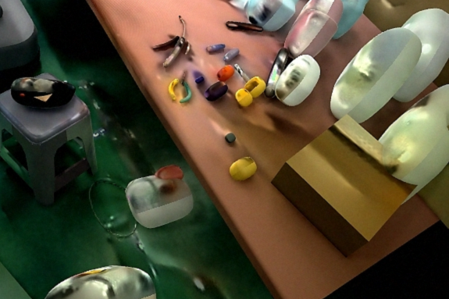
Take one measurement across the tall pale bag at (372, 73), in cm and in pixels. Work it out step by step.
Physical size ≈ 22.1 cm
Edges: (353, 57), (395, 92)
Size in pixels = √((395 - 353)² + (92 - 57)²) = 55 px
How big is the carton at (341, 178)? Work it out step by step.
Physical size ≈ 35.6 cm
Edges: (307, 144), (385, 222)
Size in pixels = √((385 - 307)² + (222 - 144)²) = 110 px
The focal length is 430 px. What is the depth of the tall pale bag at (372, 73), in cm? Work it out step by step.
Depth = focal length · physical size / size in pixels = 430 · 22.1 / 55 = 172.8 cm
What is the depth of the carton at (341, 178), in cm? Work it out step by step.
Depth = focal length · physical size / size in pixels = 430 · 35.6 / 110 = 139.2 cm
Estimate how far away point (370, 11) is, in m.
2.29
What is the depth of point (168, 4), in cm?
196.4
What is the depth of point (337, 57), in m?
2.05
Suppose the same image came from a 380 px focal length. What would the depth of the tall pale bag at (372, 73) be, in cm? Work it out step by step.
Depth = focal length · physical size / size in pixels = 380 · 22.1 / 55 = 152.7 cm
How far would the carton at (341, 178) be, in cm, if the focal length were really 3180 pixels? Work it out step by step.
Depth = focal length · physical size / size in pixels = 3180 · 35.6 / 110 = 1029.2 cm
